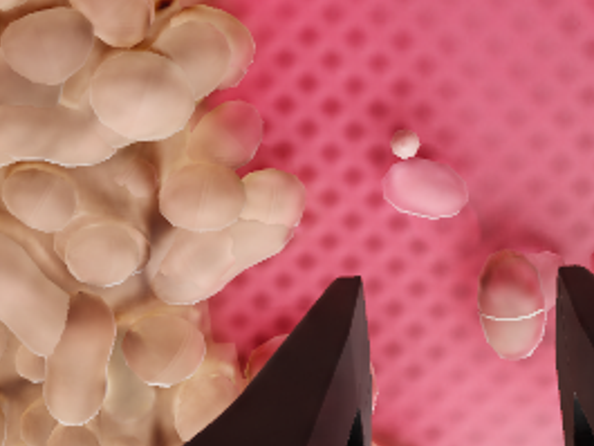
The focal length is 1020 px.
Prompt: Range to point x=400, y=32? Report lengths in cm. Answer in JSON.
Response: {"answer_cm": 17.9}

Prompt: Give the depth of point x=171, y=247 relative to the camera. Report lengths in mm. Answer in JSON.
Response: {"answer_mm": 183}

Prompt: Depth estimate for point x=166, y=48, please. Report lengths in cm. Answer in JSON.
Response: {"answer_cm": 16.7}

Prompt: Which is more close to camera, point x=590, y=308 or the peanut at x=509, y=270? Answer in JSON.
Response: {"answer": "point x=590, y=308"}

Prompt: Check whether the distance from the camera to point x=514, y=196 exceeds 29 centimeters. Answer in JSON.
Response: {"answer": false}

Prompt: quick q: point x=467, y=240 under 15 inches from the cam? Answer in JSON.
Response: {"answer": true}

